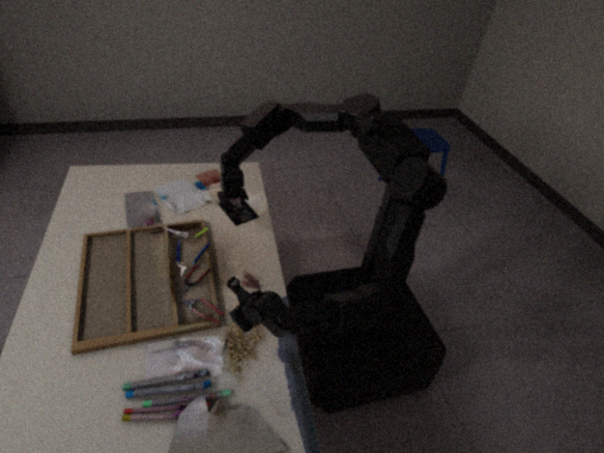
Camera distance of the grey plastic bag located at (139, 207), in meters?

1.6 meters

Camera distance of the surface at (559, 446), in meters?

1.8 meters

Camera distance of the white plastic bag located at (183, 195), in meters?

1.7 meters

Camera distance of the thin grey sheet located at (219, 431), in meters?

1.1 meters

